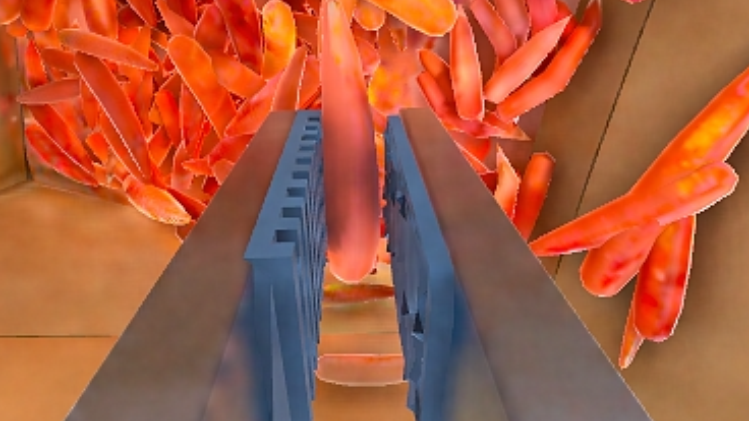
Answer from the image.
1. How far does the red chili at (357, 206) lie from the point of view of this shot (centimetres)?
7.0
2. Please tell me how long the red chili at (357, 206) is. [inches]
1.8
